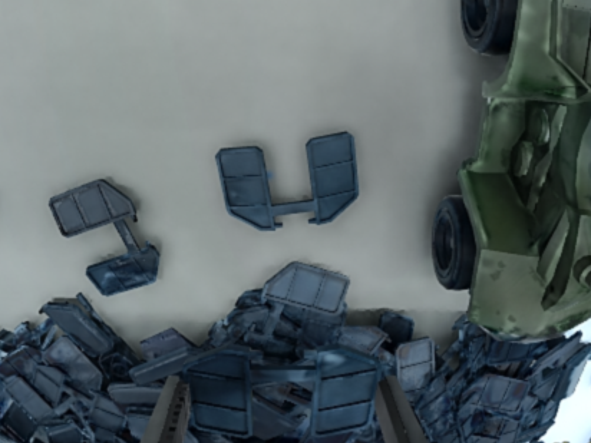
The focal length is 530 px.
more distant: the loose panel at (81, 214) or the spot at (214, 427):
the loose panel at (81, 214)
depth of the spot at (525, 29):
15.7 centimeters
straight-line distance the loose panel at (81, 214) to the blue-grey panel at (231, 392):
13.6 centimeters
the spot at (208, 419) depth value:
17.6 centimeters
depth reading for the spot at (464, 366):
28.0 centimeters
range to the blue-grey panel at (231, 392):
16.6 centimeters
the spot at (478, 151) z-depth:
22.2 centimeters
